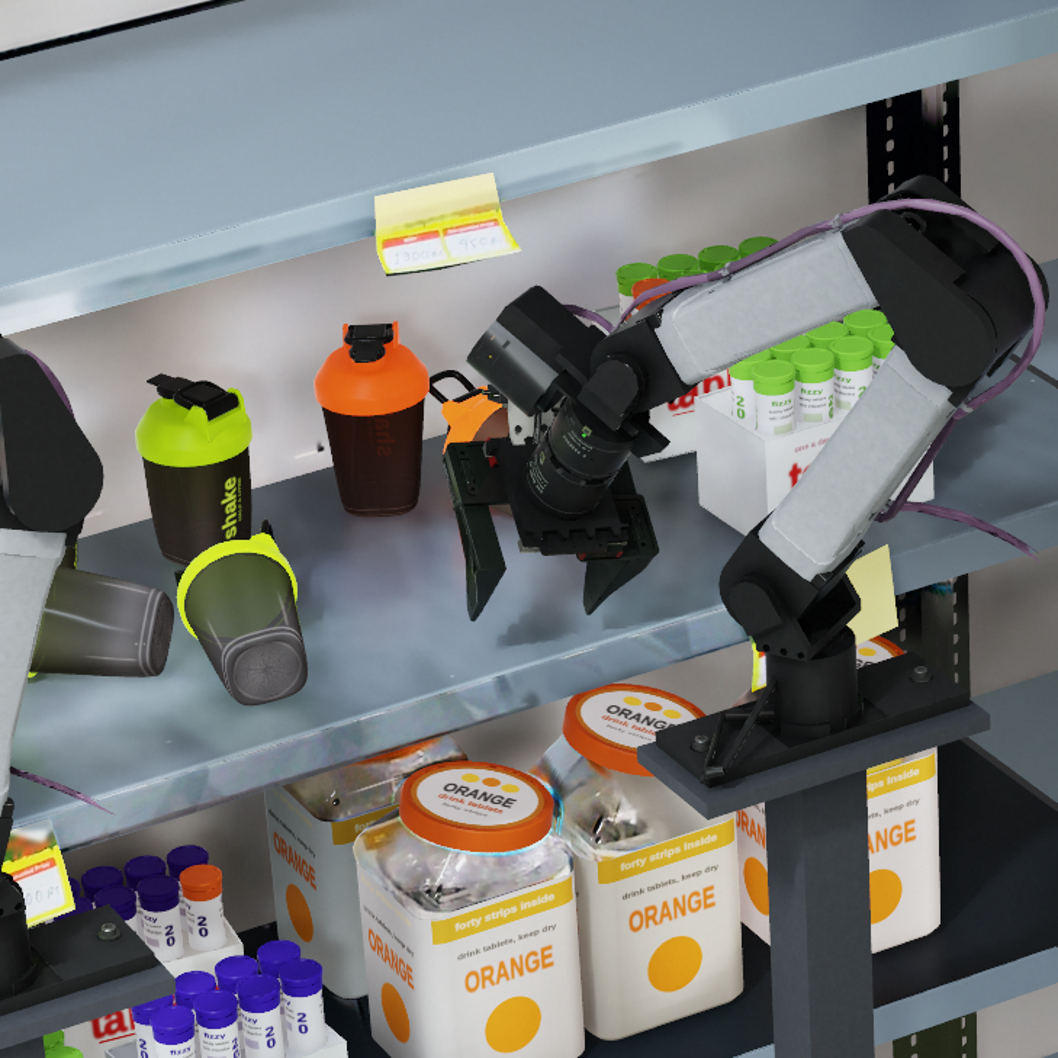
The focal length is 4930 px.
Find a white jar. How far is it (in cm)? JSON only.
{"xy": [457, 938], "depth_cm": 366.9}
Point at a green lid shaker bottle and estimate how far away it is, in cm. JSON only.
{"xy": [256, 621], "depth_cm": 348.2}
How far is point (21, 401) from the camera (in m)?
2.974
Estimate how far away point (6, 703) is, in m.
3.081
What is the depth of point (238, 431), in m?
3.653
